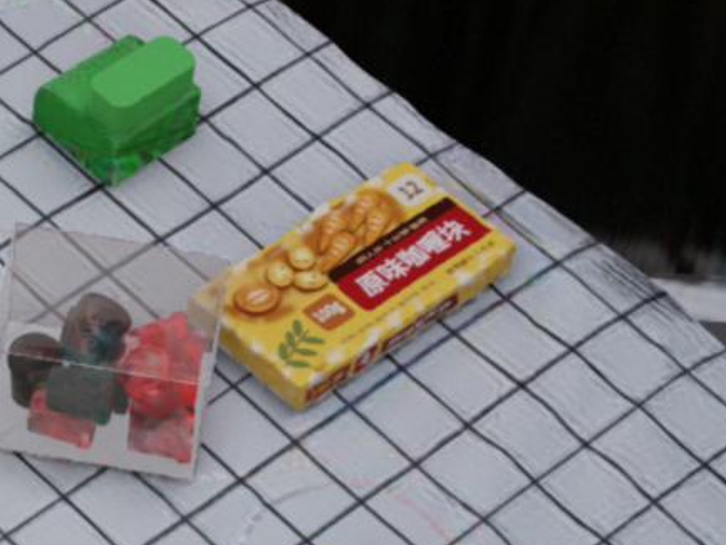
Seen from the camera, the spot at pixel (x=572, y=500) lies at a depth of 1.80 meters.
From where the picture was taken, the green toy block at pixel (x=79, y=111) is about 1.89 meters away.
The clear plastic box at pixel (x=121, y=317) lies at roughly 1.75 meters from the camera.
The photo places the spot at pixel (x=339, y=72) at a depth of 1.98 meters.
